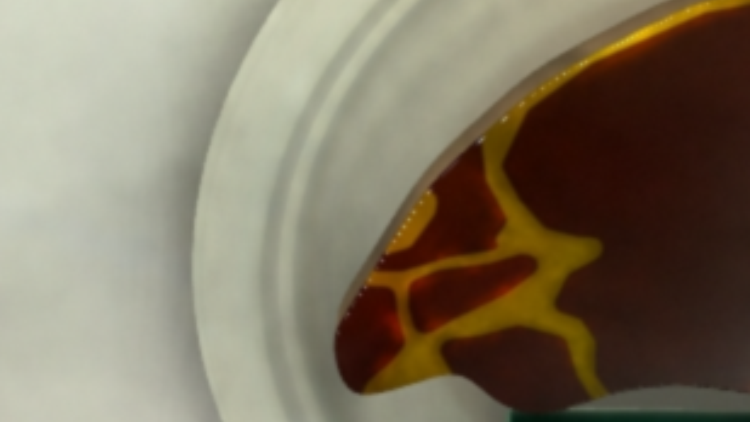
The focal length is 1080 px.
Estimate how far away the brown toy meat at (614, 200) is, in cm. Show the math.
Physical size ≈ 5.5 cm
Opposite edges: (604, 29), (627, 390)
Size in pixels = √((627 - 604)² + (390 - 29)²) = 362 px
Depth = focal length × physical size / size in pixels = 1080 × 5.5 / 362 = 16.4 cm
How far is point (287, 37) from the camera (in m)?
0.146
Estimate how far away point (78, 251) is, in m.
0.173
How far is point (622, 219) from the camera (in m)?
0.156
